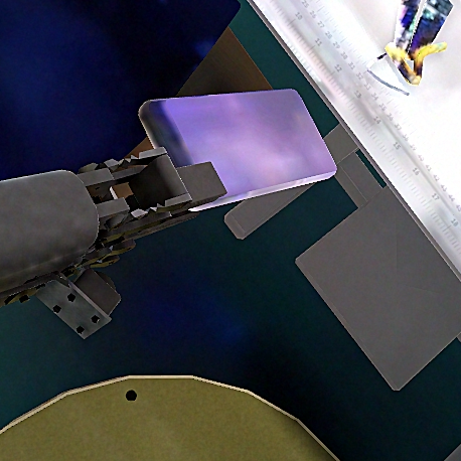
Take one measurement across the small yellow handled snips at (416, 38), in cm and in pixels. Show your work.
Physical size ≈ 4.2 cm
Edges: (395, 29), (443, 51)
Size in pixels = √((443 - 395)² + (51 - 29)²) = 53 px
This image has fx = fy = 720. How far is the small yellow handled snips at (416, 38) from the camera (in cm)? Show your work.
Distance = focal length · physical size / size in pixels = 720 · 4.2 / 53 = 57.1 cm
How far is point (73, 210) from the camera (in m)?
0.331
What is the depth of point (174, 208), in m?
0.388
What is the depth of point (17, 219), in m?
0.309
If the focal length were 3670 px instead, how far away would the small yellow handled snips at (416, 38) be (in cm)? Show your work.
Distance = focal length · physical size / size in pixels = 3670 · 4.2 / 53 = 290.8 cm
